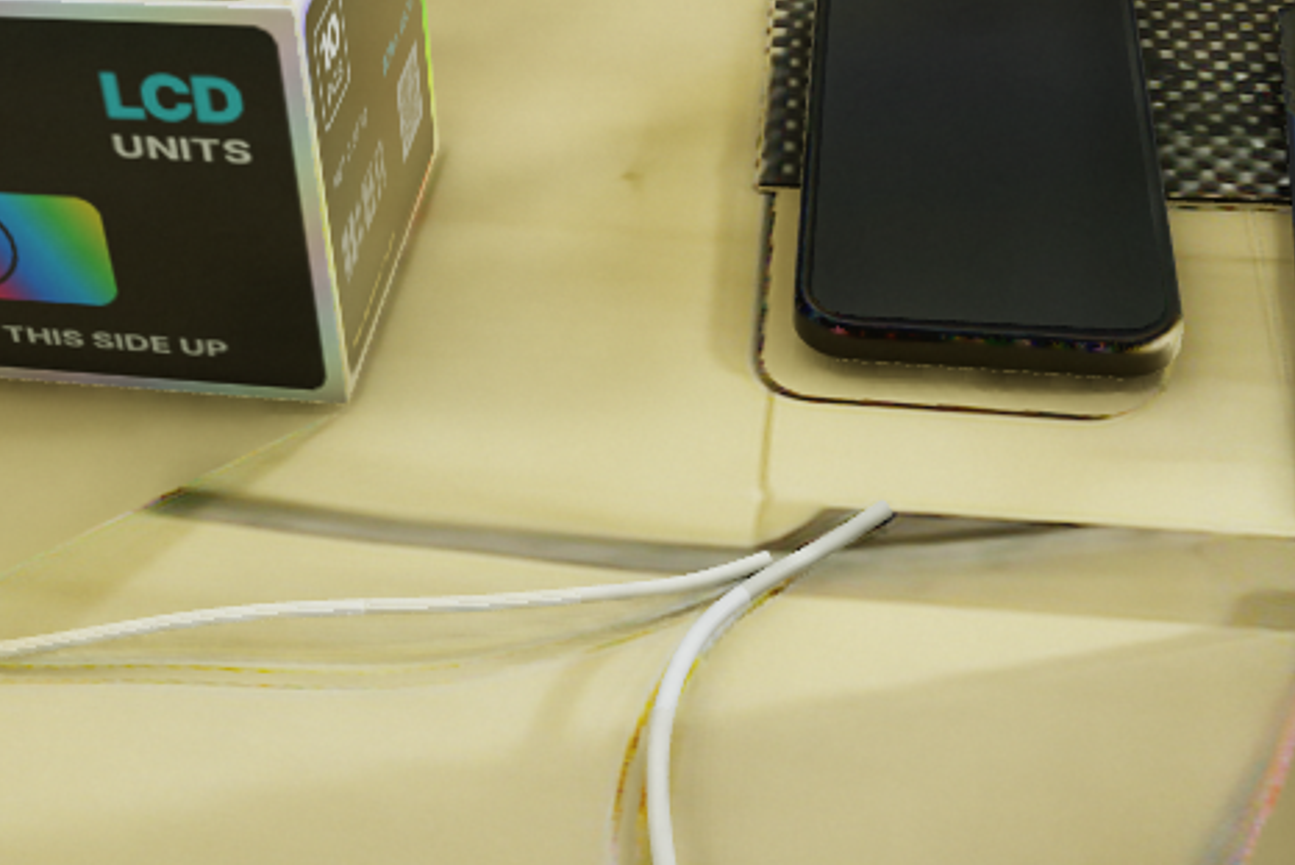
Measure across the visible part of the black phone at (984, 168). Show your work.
Actual size ≈ 7.6 cm
Edge pixels: (803, 157), (1161, 180)
Apparent size = √((1161 − 803)² + (180 − 157)²) = 359 px
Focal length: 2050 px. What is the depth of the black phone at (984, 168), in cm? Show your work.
Distance from the camera = focal length × actual size ÷ apparent size = 2050 × 7.6 ÷ 359 = 43.4 cm
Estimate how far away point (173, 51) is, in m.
0.377
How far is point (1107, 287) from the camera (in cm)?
41.5
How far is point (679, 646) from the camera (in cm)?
35.9
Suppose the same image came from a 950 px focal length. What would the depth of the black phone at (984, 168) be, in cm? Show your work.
Distance from the camera = focal length × actual size ÷ apparent size = 950 × 7.6 ÷ 359 = 20.1 cm
